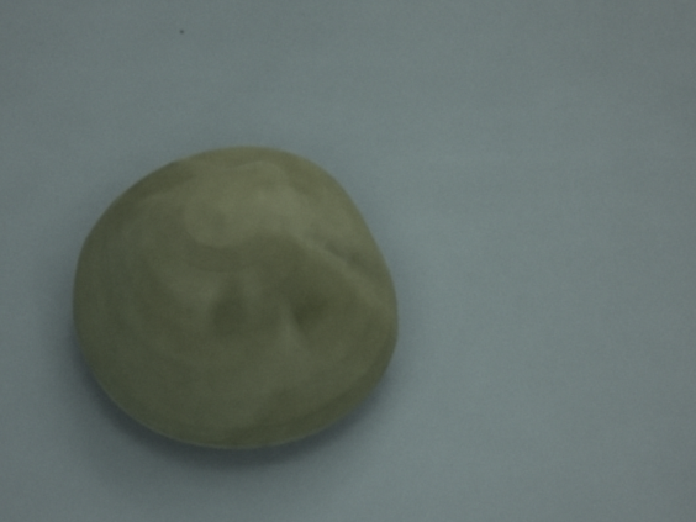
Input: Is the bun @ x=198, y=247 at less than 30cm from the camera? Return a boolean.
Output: False
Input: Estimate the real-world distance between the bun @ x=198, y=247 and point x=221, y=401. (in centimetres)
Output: About 3.0cm
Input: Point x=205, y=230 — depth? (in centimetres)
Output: About 51.7cm
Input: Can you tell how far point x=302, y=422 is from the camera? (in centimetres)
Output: About 53.3cm
